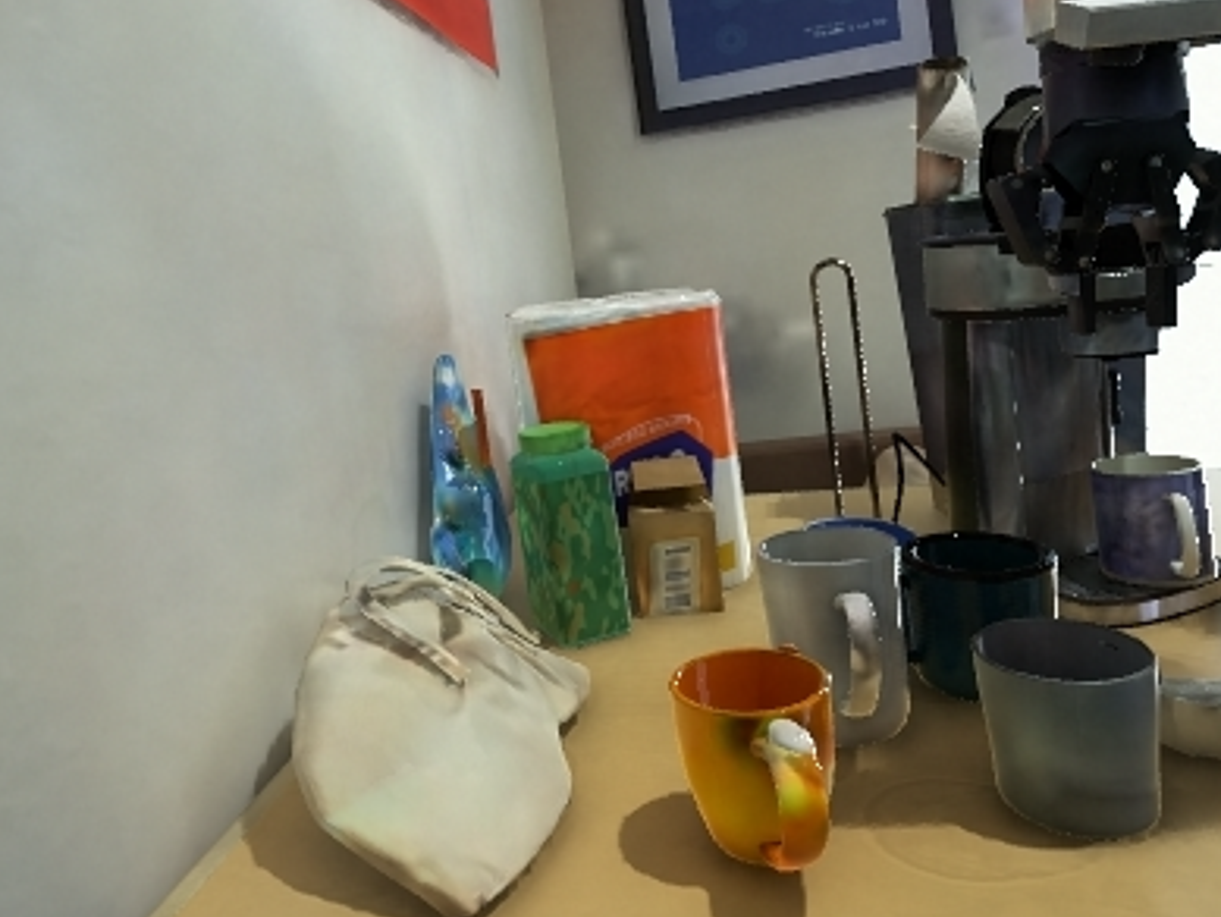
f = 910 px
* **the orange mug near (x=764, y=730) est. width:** 8 centimetres.
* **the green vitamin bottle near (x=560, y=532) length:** 17 centimetres.
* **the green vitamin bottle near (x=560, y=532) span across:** 10 centimetres.
